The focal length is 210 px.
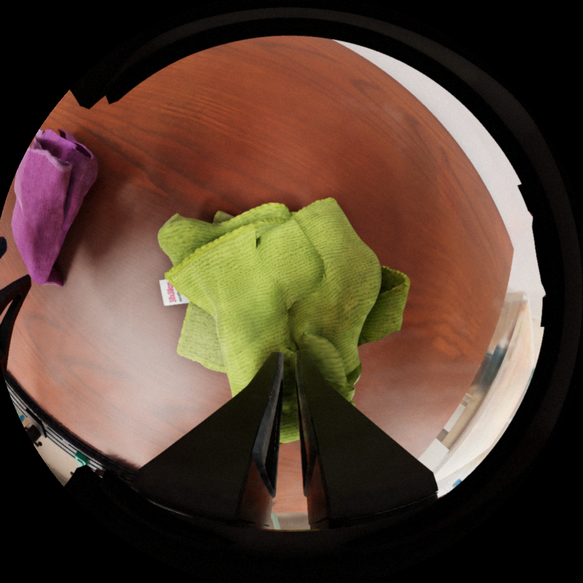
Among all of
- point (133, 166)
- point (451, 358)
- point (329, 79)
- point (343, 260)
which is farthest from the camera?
point (451, 358)

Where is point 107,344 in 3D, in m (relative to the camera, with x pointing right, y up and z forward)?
(-0.186, -0.053, 0.146)

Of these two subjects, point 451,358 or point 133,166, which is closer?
point 133,166

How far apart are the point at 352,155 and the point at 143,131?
21.8 cm

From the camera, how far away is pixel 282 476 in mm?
225

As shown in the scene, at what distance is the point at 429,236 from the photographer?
21.7 cm

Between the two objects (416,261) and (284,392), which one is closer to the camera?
(284,392)

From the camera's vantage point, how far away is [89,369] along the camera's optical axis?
141mm

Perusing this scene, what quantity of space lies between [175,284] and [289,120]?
0.606ft

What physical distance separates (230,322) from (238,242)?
0.047 m

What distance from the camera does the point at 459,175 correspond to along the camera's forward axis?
0.223 metres

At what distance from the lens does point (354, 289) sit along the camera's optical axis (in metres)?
0.095

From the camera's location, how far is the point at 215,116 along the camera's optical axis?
0.139 m

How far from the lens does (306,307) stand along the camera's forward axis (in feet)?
0.380

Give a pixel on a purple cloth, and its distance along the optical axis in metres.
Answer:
(59, 281), 0.114 metres

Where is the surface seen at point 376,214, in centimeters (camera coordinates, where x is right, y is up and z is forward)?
(8.9, 8.1, 19.4)

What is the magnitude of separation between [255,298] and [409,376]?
0.830 ft

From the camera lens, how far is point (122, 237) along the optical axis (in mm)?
139
